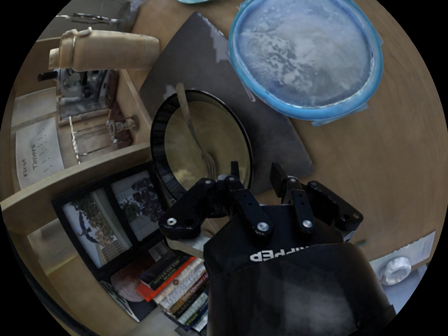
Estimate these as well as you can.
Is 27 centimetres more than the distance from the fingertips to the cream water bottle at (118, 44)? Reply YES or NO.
NO.
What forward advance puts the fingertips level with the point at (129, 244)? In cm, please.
3.9
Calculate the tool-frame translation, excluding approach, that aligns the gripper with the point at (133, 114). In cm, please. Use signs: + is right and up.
(-30.0, 5.0)
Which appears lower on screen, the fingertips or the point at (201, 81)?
The fingertips.
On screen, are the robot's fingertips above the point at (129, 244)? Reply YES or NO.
YES.
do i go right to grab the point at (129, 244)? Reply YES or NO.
NO.
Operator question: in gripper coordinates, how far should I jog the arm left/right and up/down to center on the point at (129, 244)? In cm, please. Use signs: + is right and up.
(-27.1, -23.1)
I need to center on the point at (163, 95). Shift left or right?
left
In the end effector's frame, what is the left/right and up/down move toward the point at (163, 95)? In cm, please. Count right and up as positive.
(-16.5, 8.9)
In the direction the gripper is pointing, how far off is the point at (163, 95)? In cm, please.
17.8
